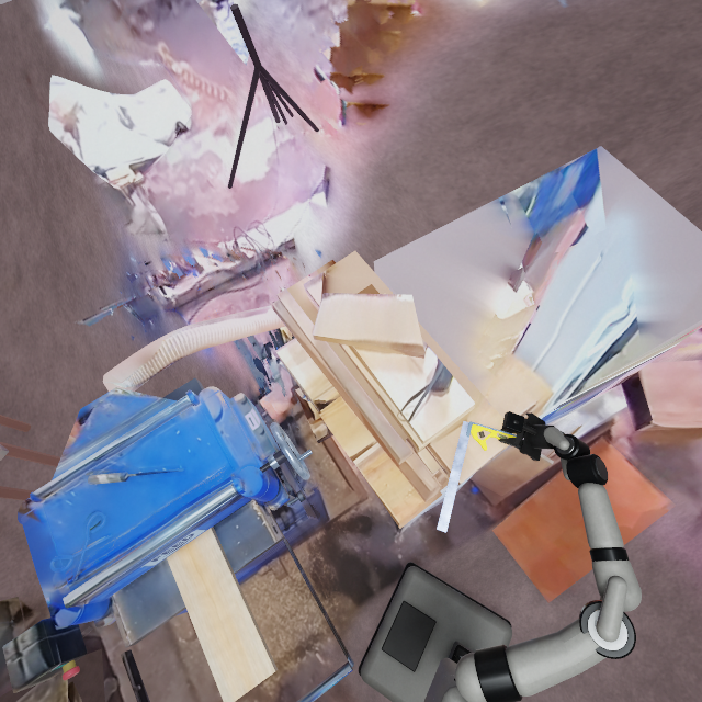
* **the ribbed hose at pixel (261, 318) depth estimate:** 1.8m.
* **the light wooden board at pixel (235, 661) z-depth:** 1.2m.
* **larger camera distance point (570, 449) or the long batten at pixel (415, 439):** The long batten at pixel (415, 439).
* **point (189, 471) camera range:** 1.3m.
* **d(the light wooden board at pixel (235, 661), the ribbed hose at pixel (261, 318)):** 1.2m.
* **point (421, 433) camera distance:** 1.1m.
